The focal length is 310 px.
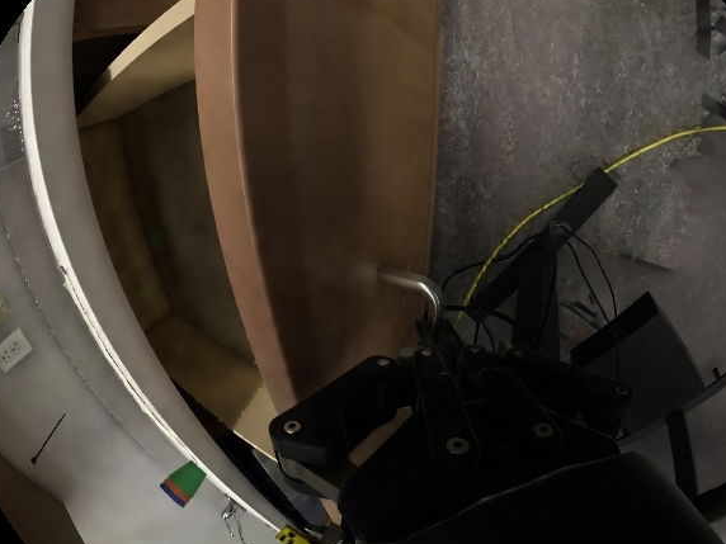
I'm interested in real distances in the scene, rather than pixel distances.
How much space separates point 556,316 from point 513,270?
0.33 m

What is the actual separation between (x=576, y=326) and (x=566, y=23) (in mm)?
934

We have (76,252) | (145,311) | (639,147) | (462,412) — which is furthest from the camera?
(639,147)

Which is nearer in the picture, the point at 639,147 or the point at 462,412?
the point at 462,412

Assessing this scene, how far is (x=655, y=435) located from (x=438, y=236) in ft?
4.67

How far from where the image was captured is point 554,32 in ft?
1.65

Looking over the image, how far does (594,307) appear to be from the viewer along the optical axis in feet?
2.57

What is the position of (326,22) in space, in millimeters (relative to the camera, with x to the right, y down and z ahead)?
(-12, -78, 73)

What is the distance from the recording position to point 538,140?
0.67 m

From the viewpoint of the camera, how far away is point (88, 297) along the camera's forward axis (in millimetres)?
150

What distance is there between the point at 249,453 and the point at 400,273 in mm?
361

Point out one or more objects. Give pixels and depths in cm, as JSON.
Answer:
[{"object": "green cup", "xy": [179, 478], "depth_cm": 49.3}]

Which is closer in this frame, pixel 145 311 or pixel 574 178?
pixel 145 311

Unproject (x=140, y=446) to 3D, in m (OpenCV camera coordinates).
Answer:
(-0.780, 0.597, 0.735)

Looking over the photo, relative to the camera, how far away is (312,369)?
11.9 centimetres

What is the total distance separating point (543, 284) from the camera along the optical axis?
54.9 cm

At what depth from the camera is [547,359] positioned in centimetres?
10.5

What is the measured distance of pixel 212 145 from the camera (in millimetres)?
68
